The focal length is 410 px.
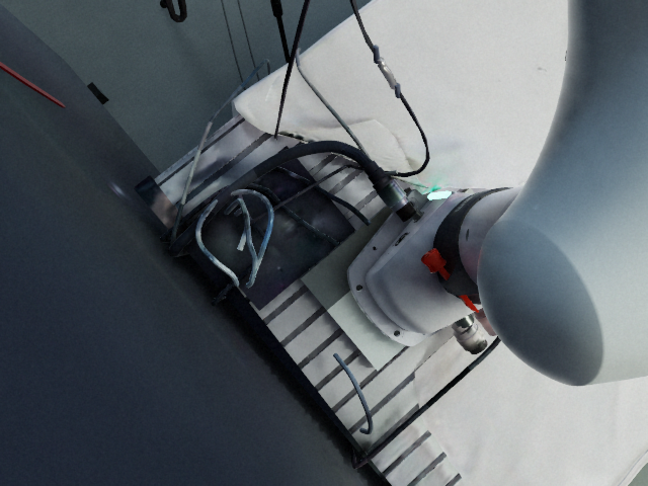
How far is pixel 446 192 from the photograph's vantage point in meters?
0.482

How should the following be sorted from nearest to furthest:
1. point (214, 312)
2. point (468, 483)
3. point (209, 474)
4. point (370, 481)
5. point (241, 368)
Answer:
point (209, 474) → point (241, 368) → point (214, 312) → point (468, 483) → point (370, 481)

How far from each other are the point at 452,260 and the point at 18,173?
40.1cm

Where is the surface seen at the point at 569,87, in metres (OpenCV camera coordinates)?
(0.126, -0.080, 0.211)

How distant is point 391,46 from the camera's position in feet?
1.959

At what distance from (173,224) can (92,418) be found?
387 millimetres

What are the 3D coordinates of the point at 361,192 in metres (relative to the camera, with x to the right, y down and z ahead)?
(0.055, -0.072, 0.591)

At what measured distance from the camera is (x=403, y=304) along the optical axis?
0.487 m

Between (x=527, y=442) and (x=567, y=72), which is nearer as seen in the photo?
(x=567, y=72)

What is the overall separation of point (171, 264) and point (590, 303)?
49.2 centimetres

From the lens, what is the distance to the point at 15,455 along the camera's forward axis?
0.495ft

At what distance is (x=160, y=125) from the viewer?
1.283 m

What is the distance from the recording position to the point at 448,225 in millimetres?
437

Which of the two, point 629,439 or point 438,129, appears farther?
point 629,439

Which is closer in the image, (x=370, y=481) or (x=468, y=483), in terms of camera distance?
(x=468, y=483)

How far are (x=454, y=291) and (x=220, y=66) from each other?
1168mm

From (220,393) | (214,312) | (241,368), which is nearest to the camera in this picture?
(220,393)

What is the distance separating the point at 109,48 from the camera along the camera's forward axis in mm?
1269

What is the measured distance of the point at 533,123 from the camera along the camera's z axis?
62.1cm

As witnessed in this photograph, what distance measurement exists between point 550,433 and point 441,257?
395 millimetres

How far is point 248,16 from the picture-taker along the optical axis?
1319 millimetres

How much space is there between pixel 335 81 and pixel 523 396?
542 millimetres

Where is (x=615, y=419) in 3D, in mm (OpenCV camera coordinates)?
(441, 268, 620)
